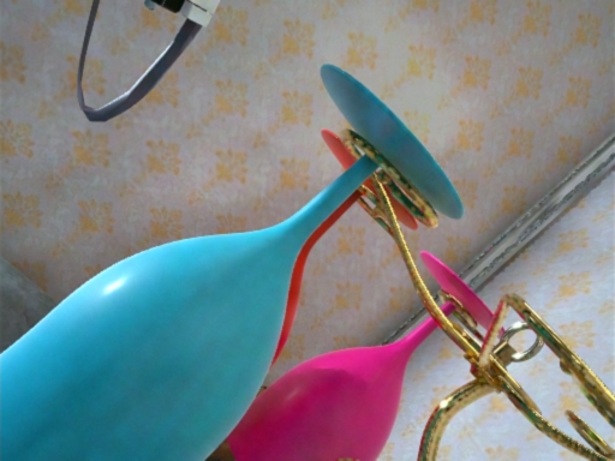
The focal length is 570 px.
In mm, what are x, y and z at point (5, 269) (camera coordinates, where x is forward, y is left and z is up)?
(679, 360, -47)

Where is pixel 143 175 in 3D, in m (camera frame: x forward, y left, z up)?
(0.789, 0.227, 0.076)

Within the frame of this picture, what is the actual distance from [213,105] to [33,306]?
346 mm

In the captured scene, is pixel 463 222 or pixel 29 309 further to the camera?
pixel 463 222

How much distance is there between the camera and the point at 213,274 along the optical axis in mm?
191

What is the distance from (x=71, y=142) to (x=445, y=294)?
0.585m

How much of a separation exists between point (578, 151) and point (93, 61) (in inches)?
30.30

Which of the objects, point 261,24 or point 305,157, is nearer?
point 261,24

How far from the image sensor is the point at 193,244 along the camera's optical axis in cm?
20.3

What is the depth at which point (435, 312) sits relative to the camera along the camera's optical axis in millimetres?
259

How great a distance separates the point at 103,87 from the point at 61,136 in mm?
85

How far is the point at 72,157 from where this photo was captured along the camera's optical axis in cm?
76.0

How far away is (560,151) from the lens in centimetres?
94.9

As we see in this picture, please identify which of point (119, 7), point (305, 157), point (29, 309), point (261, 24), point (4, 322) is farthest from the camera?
point (305, 157)

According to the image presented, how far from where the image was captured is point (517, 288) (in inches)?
35.01

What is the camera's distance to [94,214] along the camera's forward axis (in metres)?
0.788

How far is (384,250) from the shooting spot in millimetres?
916
